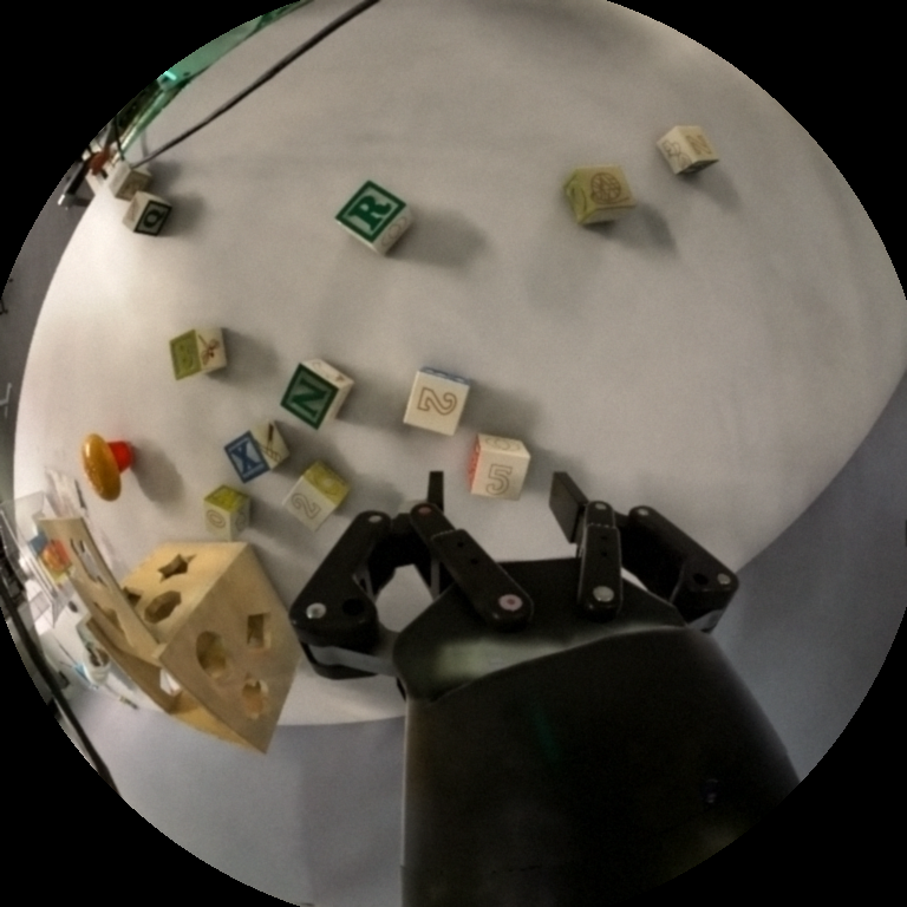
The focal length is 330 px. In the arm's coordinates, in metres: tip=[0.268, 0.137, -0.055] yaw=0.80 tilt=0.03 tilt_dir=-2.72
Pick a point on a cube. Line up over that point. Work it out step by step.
Cube: at (488, 478)
Spot straight below the gripper: (493, 473)
Offset right in the picture ≈ -0.003 m
Offset up in the picture ≈ -0.003 m
Picture right, in the arm's axes = (cos(yaw), sin(yaw)) = (cos(0.80), sin(0.80)) = (0.697, 0.717)
Picture up, in the arm's axes = (-sin(yaw), cos(yaw)) = (-0.717, 0.697)
Move = offset right × picture right + offset up × picture up = -0.003 × (0.697, 0.717) + (-0.003) × (-0.717, 0.697) = (0.000, -0.004) m
New position = tip + move = (0.268, 0.137) + (0.000, -0.004) = (0.268, 0.133) m
Length of the move = √(0.000² + (-0.004)²) = 0.004 m
Already lined up (within 0.02 m)? 0.004 < 0.02, so yes
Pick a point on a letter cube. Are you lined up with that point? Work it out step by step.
Letter cube: at (428, 403)
Spot straight below the gripper: (493, 473)
Offset right in the picture ≈ -0.038 m
Offset up in the picture ≈ 0.041 m
Picture right, in the arm's axes = (cos(yaw), sin(yaw)) = (cos(0.80), sin(0.80)) = (0.697, 0.717)
Picture up, in the arm's axes = (-sin(yaw), cos(yaw)) = (-0.717, 0.697)
Move = offset right × picture right + offset up × picture up = -0.038 × (0.697, 0.717) + 0.041 × (-0.717, 0.697) = (-0.056, 0.001) m
New position = tip + move = (0.268, 0.137) + (-0.056, 0.001) = (0.212, 0.138) m
Length of the move = √((-0.056)² + 0.001²) = 0.056 m
Lined up (within 0.02 m)? 0.056 ≥ 0.02, so no
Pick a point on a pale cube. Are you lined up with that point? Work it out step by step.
Pale cube: at (600, 198)
Spot straight below the gripper: (493, 473)
Offset right in the picture ≈ 0.057 m
Offset up in the picture ≈ 0.167 m
Picture right, in the arm's axes = (cos(yaw), sin(yaw)) = (cos(0.80), sin(0.80)) = (0.697, 0.717)
Picture up, in the arm's axes = (-sin(yaw), cos(yaw)) = (-0.717, 0.697)
Move = offset right × picture right + offset up × picture up = 0.057 × (0.697, 0.717) + 0.167 × (-0.717, 0.697) = (-0.080, 0.157) m
New position = tip + move = (0.268, 0.137) + (-0.080, 0.157) = (0.188, 0.294) m
Length of the move = √((-0.080)² + 0.157²) = 0.176 m
Lined up (within 0.02 m)? 0.176 ≥ 0.02, so no
